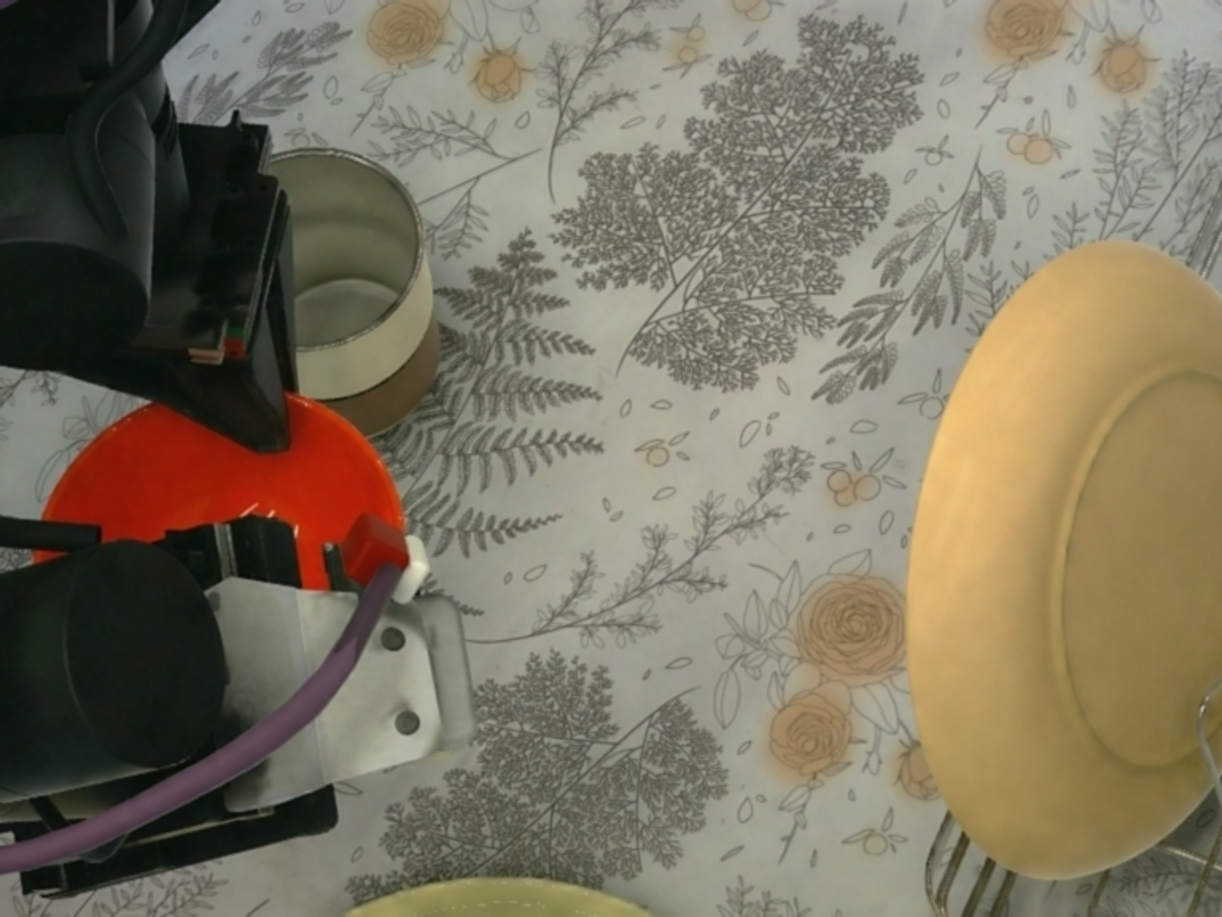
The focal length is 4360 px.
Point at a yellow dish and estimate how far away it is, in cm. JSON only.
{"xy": [1038, 613], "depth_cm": 127.9}
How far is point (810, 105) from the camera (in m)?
1.540
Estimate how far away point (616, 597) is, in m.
1.463
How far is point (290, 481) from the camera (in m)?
1.341
